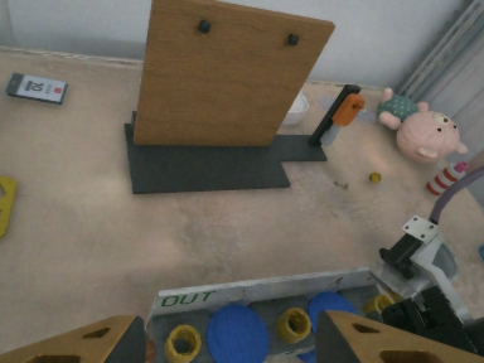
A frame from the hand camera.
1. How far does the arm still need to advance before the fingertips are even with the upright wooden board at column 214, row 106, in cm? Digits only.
44.1
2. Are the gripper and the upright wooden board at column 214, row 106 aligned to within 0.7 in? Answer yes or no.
no
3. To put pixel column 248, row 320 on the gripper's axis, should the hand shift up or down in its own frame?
down
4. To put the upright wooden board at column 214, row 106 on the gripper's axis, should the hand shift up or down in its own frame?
down
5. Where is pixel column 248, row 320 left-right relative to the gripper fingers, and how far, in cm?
2.0 right
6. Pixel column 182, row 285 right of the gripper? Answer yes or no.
no
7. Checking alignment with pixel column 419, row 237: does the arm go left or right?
right
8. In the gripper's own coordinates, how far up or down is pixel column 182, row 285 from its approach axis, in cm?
21.0 down
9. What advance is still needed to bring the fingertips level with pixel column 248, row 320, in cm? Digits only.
20.8
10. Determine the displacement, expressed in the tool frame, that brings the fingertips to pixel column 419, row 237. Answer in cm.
13.1 right, 5.8 down, 14.0 forward
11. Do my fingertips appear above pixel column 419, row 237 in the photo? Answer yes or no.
no
